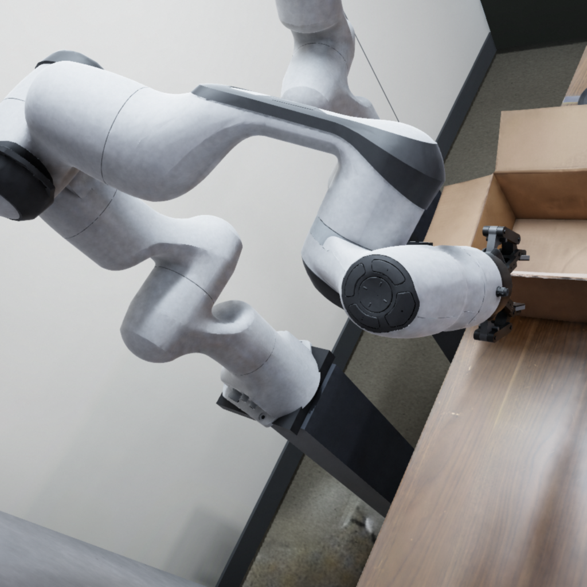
Can you tell if the spot at pixel (335,177) is more than 11in away from the camera? Return a boolean.
True

The spot at pixel (553,274) — depth?
33.2in.

Quick one: the spot at pixel (502,413) nearer the lens than the spot at pixel (337,414)? Return a boolean.
True

hey which is further back, the spot at pixel (477,280) or the spot at pixel (441,338)
The spot at pixel (441,338).

Find the distance between the spot at pixel (33,558) and the camera.
44.6in.

